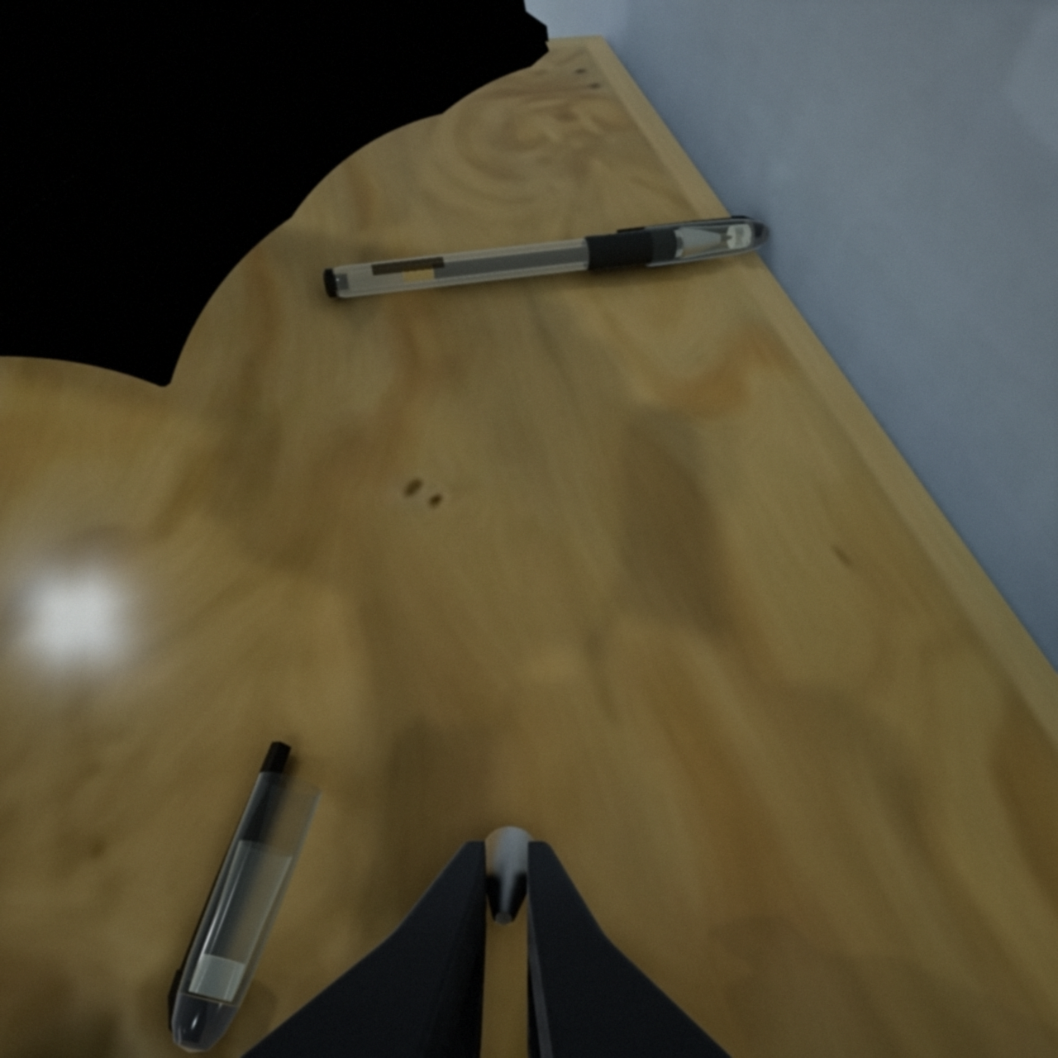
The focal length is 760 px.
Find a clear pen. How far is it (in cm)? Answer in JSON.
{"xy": [364, 278], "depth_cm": 23.6}
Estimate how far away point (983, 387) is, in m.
0.182
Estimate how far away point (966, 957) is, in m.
0.139
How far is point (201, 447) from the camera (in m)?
0.204
